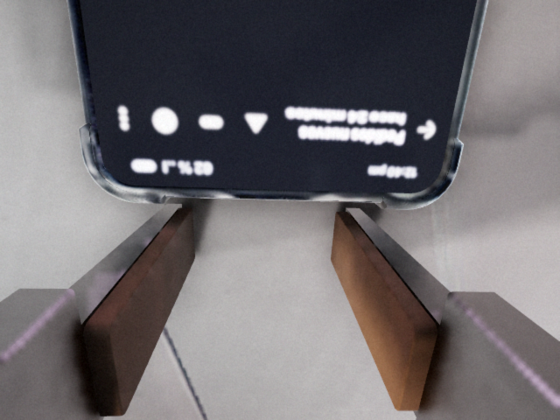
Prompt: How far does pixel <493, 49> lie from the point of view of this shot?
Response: Around 73 mm

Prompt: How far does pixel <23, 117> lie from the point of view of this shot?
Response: Around 72 mm

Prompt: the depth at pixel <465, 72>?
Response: Around 61 mm

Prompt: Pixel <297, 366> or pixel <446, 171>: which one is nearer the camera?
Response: Pixel <446, 171>

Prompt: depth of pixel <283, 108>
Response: Around 61 mm

